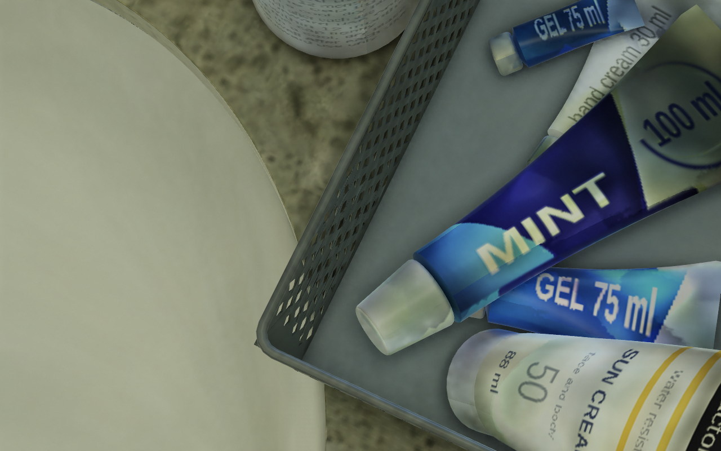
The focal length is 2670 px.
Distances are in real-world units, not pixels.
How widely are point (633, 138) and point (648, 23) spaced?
0.051m

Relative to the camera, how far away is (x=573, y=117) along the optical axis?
2.838ft

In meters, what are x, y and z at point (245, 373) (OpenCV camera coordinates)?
(-0.043, 0.056, 1.007)

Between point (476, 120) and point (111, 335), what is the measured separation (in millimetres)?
209

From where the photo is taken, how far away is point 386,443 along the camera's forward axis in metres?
0.862

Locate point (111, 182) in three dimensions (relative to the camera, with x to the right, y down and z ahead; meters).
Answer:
(-0.094, -0.016, 1.005)

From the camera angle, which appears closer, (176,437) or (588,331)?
(588,331)

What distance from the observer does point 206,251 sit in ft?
3.267

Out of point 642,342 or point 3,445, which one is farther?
point 3,445

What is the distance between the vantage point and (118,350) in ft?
3.366

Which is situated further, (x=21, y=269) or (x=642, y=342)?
(x=21, y=269)

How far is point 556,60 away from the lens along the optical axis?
34.95 inches

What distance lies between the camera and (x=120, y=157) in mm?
995

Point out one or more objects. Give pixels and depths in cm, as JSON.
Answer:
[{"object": "toothpaste tube", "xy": [546, 208], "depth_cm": 83.3}, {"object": "small blue tube", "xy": [541, 38], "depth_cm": 87.3}]

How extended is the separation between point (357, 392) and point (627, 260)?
11.6 cm

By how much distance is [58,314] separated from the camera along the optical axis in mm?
1028

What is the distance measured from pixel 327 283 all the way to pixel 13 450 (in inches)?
8.58

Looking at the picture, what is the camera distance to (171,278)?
101.3 cm
